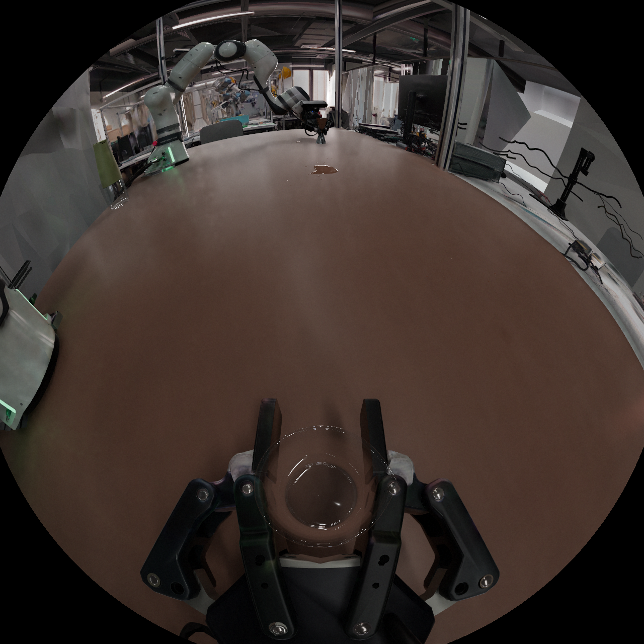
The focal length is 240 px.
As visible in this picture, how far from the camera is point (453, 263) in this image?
27.5 cm

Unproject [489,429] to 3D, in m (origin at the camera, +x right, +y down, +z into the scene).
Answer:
(0.135, 0.086, 0.145)

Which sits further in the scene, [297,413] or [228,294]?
[228,294]

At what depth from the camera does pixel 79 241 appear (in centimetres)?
38.2

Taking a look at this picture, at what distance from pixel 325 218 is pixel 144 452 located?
0.360m

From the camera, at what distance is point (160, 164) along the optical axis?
71.2cm

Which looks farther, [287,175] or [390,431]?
[287,175]

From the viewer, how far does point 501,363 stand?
0.182 m

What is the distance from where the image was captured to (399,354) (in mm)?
191

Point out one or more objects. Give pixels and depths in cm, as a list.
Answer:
- clear glass (318, 507): 8.8 cm
- green bottle (108, 164): 38.2 cm

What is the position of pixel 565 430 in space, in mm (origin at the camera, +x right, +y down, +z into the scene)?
(242, 108, 129)

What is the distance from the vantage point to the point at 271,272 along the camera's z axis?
25.5 centimetres

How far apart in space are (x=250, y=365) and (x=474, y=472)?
0.196 m

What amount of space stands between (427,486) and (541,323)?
11.22 inches

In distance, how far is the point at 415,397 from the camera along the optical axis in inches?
6.58

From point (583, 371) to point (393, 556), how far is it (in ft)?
1.088

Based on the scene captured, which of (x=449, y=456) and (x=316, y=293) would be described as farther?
(x=316, y=293)

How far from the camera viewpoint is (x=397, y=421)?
15.6 cm
